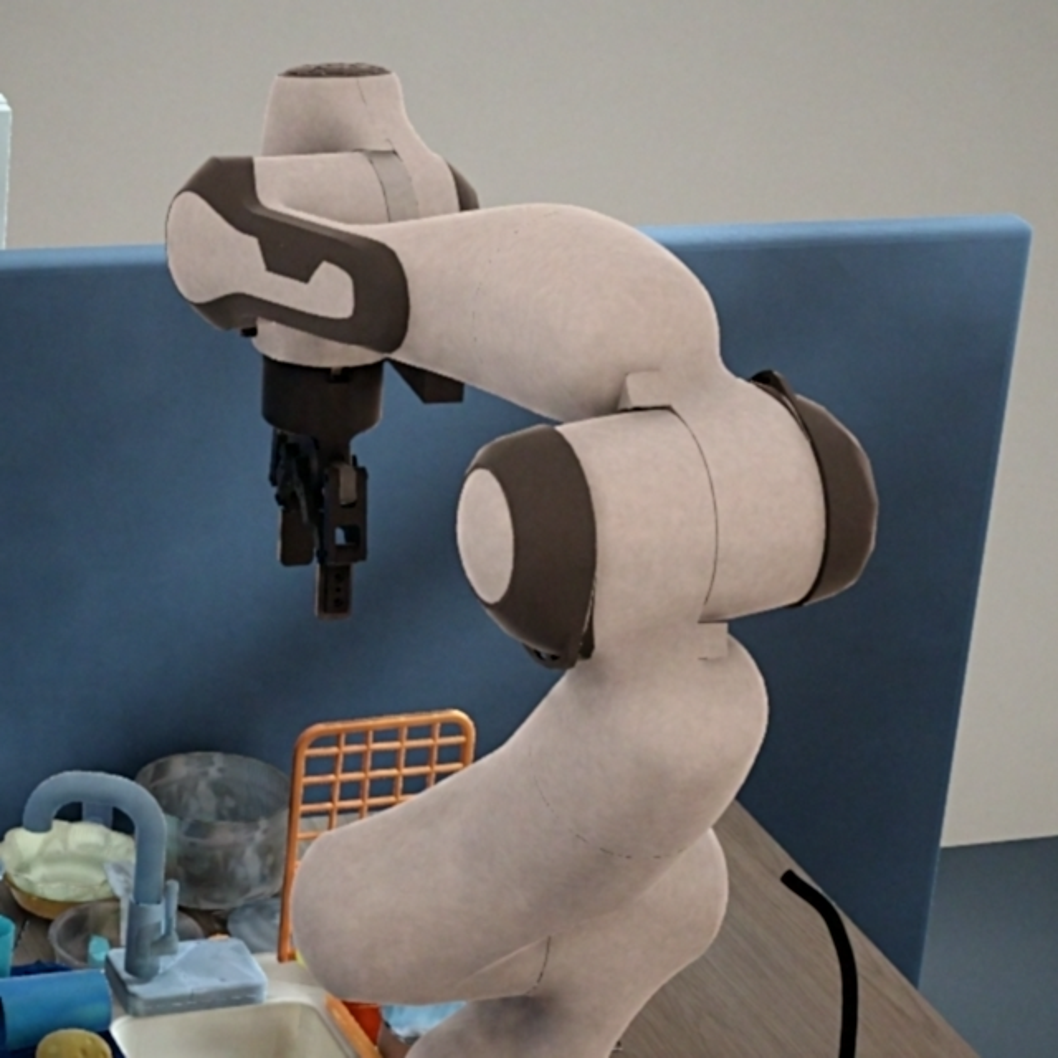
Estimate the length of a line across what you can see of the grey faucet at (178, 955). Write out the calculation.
True span ≈ 9.7 cm
Edges: (104, 955), (252, 955)
Span in pixels = 252 - 104 = 148 px
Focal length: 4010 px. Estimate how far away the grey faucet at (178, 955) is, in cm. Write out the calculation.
Depth = focal length × true span / span in pixels = 4010 × 9.7 / 148 = 262.8 cm
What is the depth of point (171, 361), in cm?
292.4
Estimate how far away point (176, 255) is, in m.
2.302
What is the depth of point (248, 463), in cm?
298.1
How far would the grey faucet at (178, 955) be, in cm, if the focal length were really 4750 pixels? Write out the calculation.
Depth = focal length × true span / span in pixels = 4750 × 9.7 / 148 = 311.3 cm
